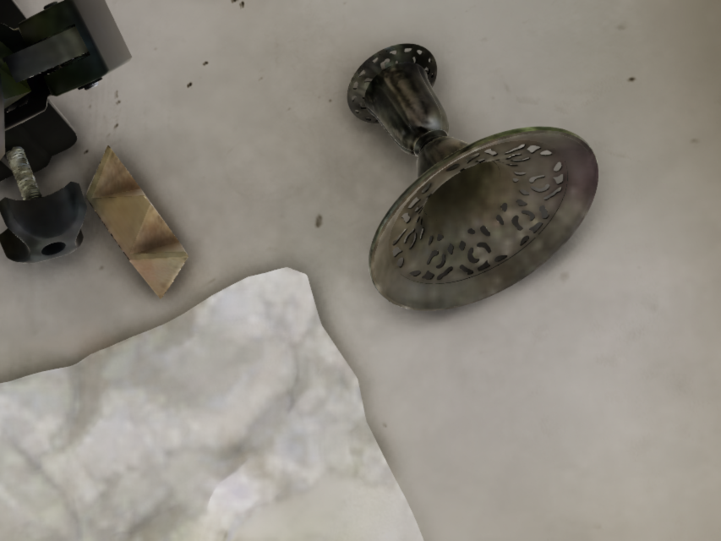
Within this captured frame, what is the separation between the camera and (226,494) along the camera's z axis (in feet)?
1.291

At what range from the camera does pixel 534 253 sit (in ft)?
1.348

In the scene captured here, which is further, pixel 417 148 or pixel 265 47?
pixel 265 47

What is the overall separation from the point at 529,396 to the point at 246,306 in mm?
121

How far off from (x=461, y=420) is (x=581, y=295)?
7.1cm

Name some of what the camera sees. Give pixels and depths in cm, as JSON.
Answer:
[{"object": "dark metal candlestick", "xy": [468, 200], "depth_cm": 40.4}, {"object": "brown block", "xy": [118, 215], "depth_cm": 42.1}]

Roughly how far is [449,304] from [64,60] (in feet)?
0.579

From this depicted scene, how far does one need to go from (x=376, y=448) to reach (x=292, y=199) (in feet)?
0.378

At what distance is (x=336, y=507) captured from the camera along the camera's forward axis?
0.396m

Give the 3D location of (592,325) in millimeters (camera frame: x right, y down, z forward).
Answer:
(94, 22, 409)

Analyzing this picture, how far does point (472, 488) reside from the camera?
1.295 ft

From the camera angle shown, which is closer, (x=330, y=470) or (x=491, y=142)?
(x=491, y=142)

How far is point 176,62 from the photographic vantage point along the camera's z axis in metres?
0.466

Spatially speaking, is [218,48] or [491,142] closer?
[491,142]

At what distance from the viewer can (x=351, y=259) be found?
428 mm

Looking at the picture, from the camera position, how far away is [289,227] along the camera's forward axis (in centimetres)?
43.5

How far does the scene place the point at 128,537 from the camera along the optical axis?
0.392m

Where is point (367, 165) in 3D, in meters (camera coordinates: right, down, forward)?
(0.003, -0.046, 0.440)
